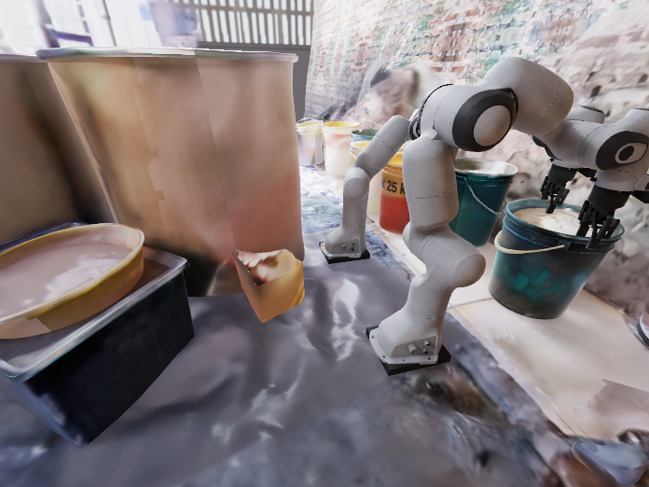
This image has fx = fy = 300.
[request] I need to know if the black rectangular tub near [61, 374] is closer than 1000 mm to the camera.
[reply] yes
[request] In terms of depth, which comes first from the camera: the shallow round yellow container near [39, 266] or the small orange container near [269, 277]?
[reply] the shallow round yellow container
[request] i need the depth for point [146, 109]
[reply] 822 mm
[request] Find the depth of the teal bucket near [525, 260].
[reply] 1008 mm
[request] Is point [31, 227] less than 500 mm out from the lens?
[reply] no
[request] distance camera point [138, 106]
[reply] 816 mm
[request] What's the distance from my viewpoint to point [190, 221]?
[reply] 1002 mm
